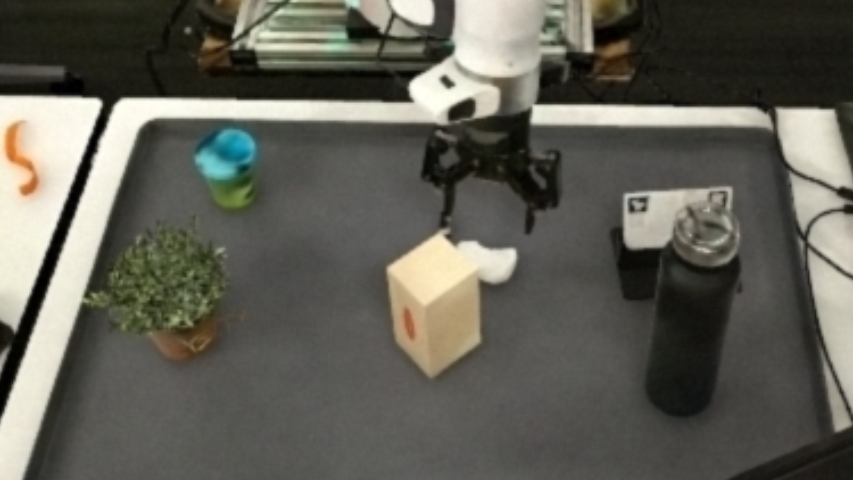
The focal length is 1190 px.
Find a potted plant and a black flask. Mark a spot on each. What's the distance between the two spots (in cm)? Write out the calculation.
Potted plant: pixel (178, 312), depth ≈ 120.0 cm
Black flask: pixel (692, 356), depth ≈ 112.6 cm
Offset in the image plane ≈ 50.2 cm
Depth offset = 120.0 − 112.6 = 7.4 cm
Straight-line distance = √(offset in the image plane² + depth offset²) = √(50.2² + 7.4²) = 50.7 cm
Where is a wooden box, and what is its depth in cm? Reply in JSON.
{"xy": [421, 294], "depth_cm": 117.7}
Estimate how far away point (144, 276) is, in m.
1.19
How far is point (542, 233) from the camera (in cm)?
138.9
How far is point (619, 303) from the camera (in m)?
1.31
